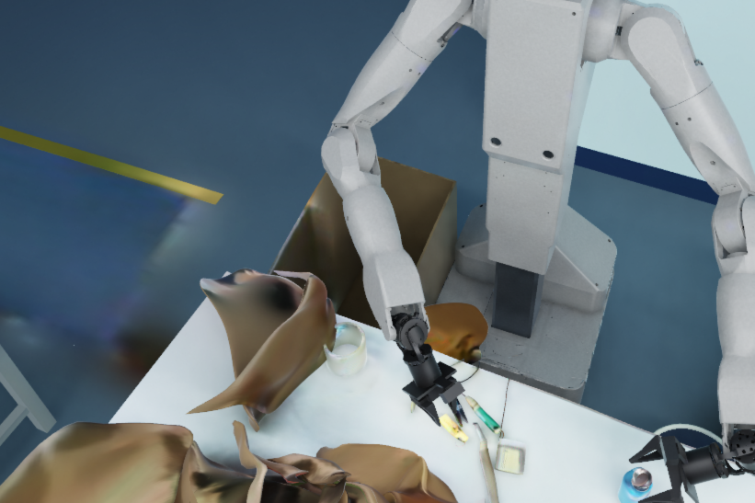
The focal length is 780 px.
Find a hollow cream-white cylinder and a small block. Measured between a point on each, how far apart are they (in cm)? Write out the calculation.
Hollow cream-white cylinder: pixel (352, 365), depth ≈ 169.9 cm
Small block: pixel (514, 463), depth ≈ 157.3 cm
Difference in the image plane ≈ 38.0 cm
Depth difference = 169.9 − 157.3 = 12.6 cm
Distance = √(difference in the image plane² + depth difference²) = √(38.0² + 12.6²) = 40.0 cm
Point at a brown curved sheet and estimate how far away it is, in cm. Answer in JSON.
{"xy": [262, 323], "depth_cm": 174.0}
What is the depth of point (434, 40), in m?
1.650
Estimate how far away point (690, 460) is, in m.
1.404
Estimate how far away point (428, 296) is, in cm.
234.0
